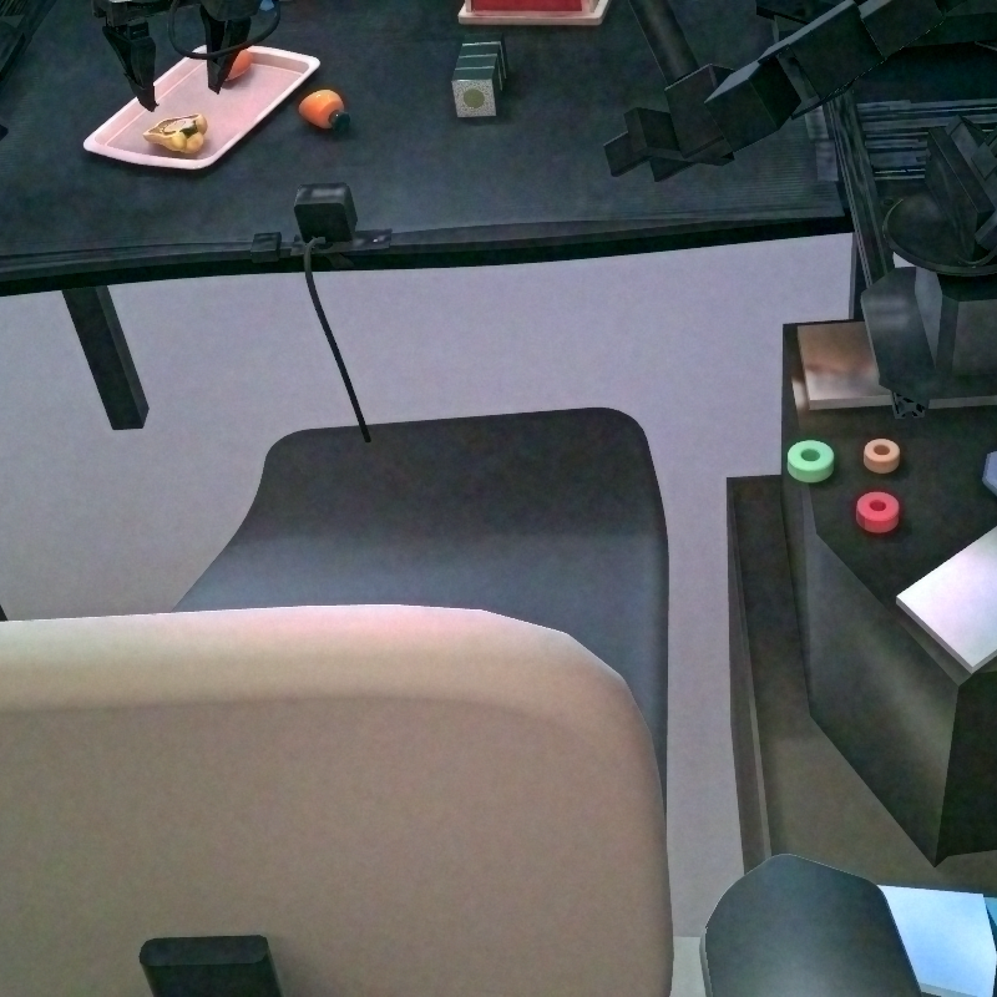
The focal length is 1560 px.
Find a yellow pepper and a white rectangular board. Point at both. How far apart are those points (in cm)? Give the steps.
Yellow pepper: at (185, 136), depth ≈ 143.3 cm
White rectangular board: at (977, 628), depth ≈ 113.1 cm
Offset in the image plane ≈ 76.7 cm
Depth offset = 143.3 − 113.1 = 30.2 cm
Distance = √(offset in the image plane² + depth offset²) = √(76.7² + 30.2²) = 82.4 cm
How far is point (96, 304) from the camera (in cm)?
223.7
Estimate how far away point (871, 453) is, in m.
1.271
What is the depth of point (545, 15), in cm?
156.5
